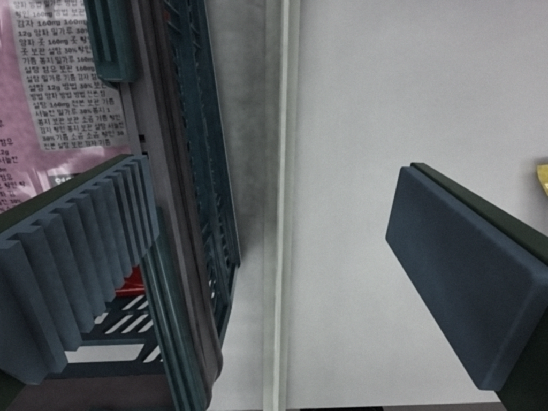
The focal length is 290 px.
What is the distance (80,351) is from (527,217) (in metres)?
0.512

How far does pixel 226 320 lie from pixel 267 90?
19.5 centimetres

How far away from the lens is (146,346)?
201 millimetres

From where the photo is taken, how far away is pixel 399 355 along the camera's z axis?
353 millimetres

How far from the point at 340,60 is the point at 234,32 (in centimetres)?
9.4

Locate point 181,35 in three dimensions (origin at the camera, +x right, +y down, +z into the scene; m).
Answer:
(-0.058, -0.107, 0.186)

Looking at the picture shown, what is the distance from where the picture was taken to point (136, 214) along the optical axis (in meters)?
0.073

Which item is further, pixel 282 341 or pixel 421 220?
pixel 282 341

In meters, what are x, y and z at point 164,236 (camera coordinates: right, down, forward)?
(-0.048, 0.014, 0.129)

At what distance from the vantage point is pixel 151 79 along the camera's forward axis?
120 mm

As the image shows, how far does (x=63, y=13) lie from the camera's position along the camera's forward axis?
162 mm

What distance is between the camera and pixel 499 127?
0.279 m

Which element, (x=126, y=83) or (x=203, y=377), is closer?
(x=126, y=83)

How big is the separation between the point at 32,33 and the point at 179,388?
0.203 m

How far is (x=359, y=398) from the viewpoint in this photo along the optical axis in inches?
14.59

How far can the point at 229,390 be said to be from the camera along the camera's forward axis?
14.18 inches

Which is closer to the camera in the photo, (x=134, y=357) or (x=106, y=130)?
(x=106, y=130)
